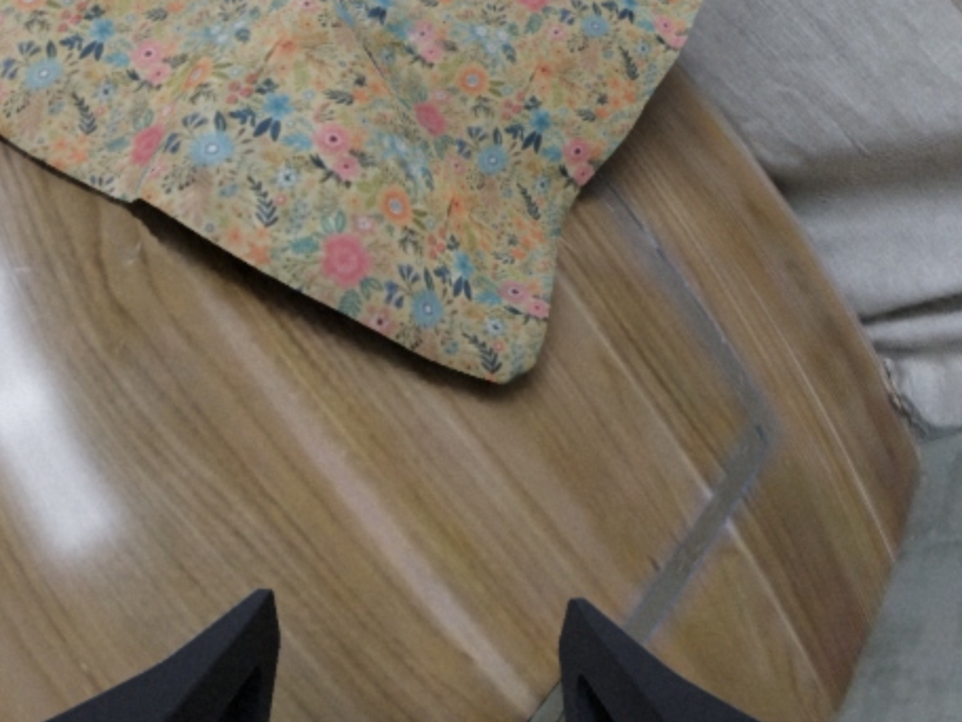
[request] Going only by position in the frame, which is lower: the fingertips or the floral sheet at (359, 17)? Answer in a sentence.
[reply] The fingertips are lower in the frame.
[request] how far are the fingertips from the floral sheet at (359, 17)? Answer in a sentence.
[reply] Distance is 307 mm.
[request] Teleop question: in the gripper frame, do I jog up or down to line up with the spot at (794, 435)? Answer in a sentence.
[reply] Move down.
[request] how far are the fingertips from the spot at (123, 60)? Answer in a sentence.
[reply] Distance is 294 mm.
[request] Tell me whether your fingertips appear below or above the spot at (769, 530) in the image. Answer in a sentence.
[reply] The fingertips appear below the spot at (769, 530) in the image.
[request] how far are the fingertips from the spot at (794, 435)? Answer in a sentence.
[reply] Distance is 395 mm.
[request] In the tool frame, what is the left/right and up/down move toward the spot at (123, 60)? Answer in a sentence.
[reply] Go 155 mm to the left and 142 mm up.
